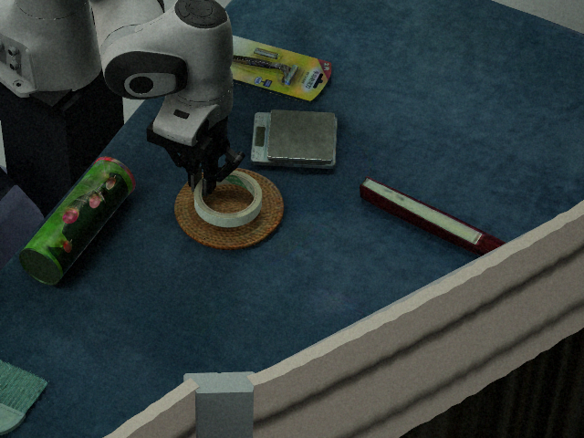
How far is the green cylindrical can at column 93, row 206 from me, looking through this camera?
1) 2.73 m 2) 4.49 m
1) 2.73 m
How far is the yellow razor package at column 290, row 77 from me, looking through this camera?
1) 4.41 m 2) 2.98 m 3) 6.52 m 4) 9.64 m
2) 2.98 m
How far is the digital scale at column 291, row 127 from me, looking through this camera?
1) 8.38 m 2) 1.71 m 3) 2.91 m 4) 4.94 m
3) 2.91 m
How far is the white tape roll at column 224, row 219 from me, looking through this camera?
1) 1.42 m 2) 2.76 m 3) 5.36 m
2) 2.76 m
